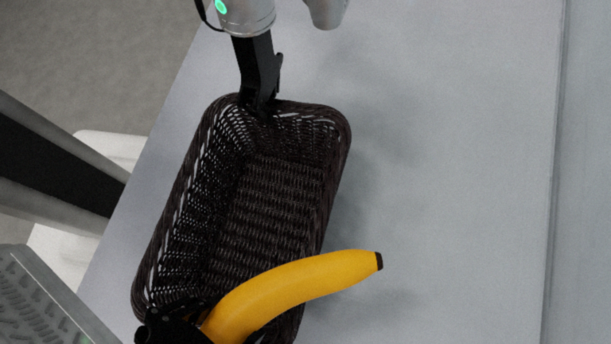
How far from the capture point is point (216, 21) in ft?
2.191

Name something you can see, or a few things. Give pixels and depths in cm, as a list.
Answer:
- yellow banana (286, 279): 32.4 cm
- dark brown basket (278, 202): 52.9 cm

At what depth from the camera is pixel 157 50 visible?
5.357 feet

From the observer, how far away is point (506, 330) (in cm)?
44.6

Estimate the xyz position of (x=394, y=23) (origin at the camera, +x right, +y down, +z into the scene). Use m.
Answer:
(0.148, -0.247, 0.623)

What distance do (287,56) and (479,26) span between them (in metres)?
0.313

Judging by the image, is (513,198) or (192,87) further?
(192,87)

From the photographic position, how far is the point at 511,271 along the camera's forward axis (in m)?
0.469

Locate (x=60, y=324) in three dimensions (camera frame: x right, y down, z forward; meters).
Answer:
(-0.088, 0.055, 0.135)

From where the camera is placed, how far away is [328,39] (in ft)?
2.055

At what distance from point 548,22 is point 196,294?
2.177 feet

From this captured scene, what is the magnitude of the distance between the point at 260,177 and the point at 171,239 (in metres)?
0.152

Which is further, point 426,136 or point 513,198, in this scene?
point 426,136

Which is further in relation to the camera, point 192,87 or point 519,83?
point 192,87

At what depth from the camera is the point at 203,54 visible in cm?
64.5

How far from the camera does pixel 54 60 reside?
167.9 centimetres

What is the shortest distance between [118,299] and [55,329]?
1.410 ft

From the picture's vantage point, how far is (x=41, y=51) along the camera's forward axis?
170.6 centimetres
